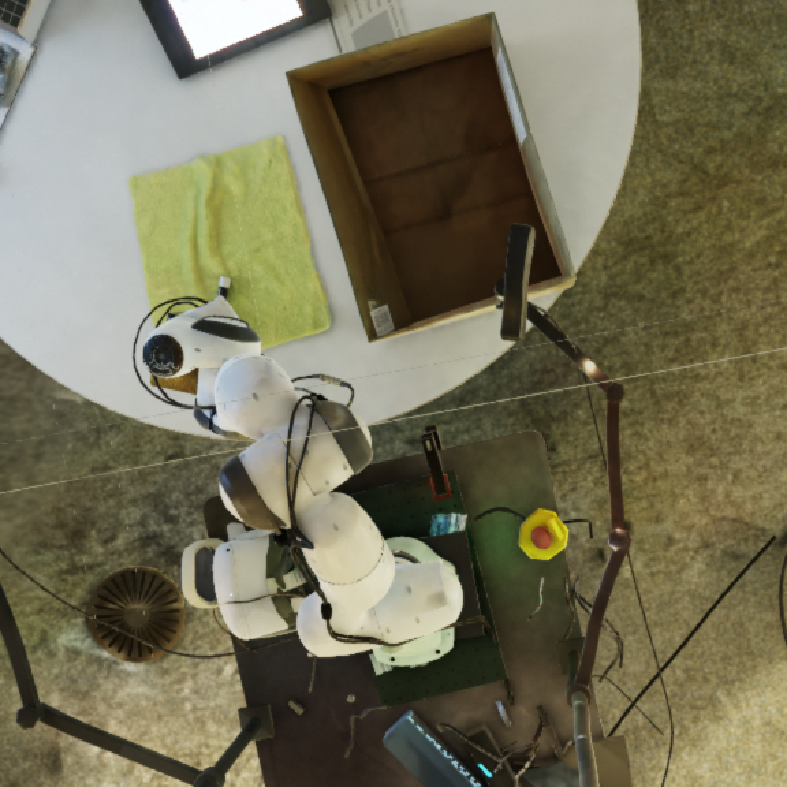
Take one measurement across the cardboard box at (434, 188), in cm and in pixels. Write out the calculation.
True size ~ 47.1 cm
Edge pixels: (389, 41), (474, 315)
Size in pixels = sqrt((474 - 389)**2 + (315 - 41)**2) = 287 px
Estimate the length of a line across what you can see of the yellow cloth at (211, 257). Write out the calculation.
True size ~ 30.4 cm
Edge pixels: (144, 275), (308, 232)
Size in pixels = sqrt((308 - 144)**2 + (275 - 232)**2) = 170 px
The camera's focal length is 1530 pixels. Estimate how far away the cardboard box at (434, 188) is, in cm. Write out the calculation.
Distance = focal length * true size / size in pixels = 1530 * 47.1 / 287 = 251.1 cm
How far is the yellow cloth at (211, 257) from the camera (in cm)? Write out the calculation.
Distance = focal length * true size / size in pixels = 1530 * 30.4 / 170 = 273.6 cm
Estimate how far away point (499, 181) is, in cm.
273.0
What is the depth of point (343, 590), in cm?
216.6
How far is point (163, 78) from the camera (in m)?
2.732
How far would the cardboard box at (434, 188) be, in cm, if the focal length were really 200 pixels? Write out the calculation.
Distance = focal length * true size / size in pixels = 200 * 47.1 / 287 = 32.8 cm
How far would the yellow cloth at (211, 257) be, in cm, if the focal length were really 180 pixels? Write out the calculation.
Distance = focal length * true size / size in pixels = 180 * 30.4 / 170 = 32.2 cm
